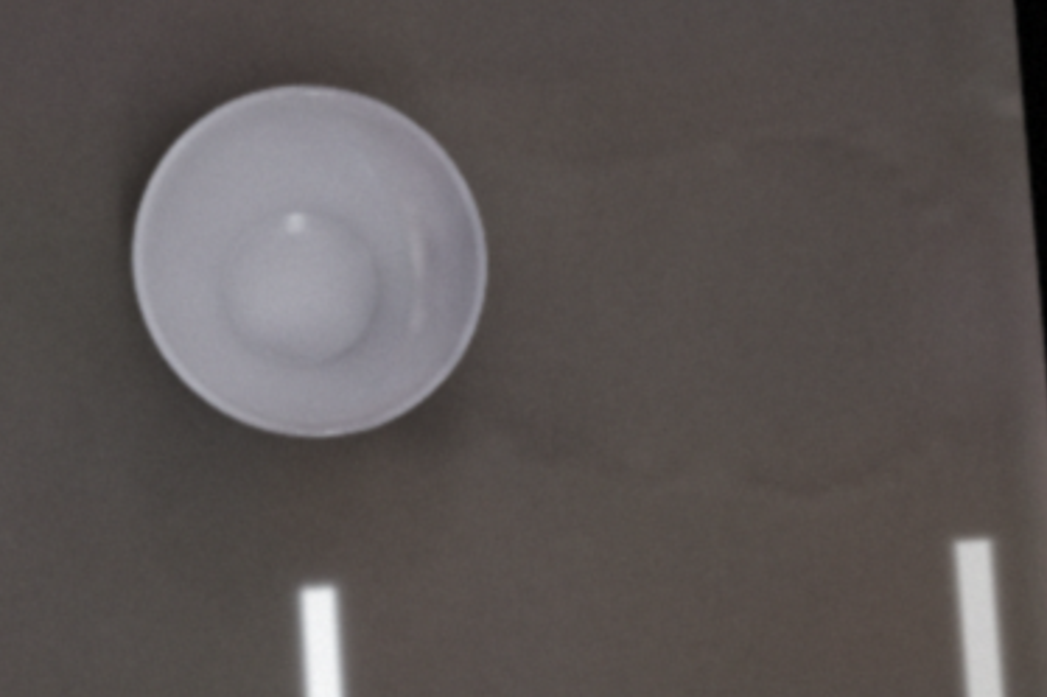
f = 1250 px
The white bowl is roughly 5.1 in across.
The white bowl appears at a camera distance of 20.3 in.
